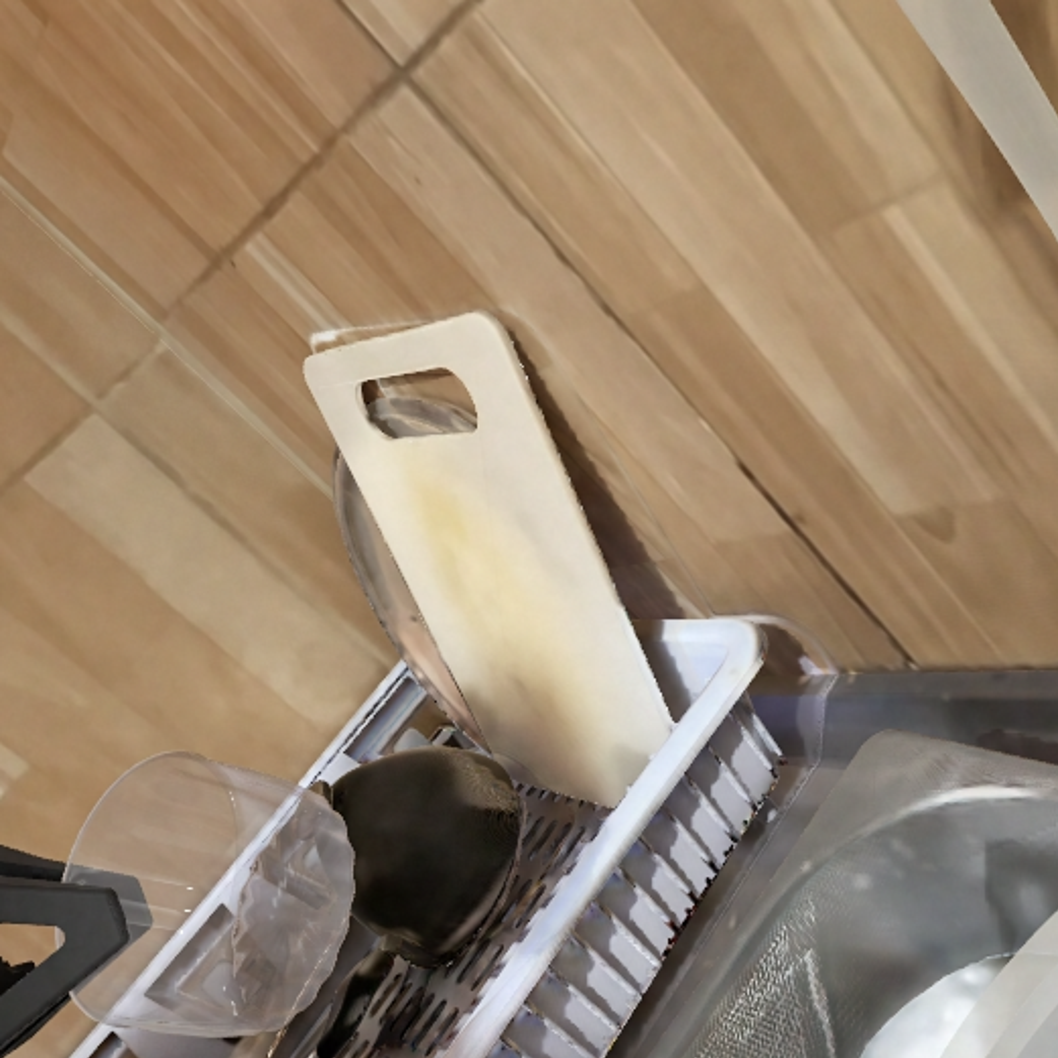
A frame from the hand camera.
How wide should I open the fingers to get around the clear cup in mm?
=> 84 mm
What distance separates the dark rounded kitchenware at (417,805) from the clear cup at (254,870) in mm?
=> 367 mm
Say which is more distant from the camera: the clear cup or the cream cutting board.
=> the cream cutting board
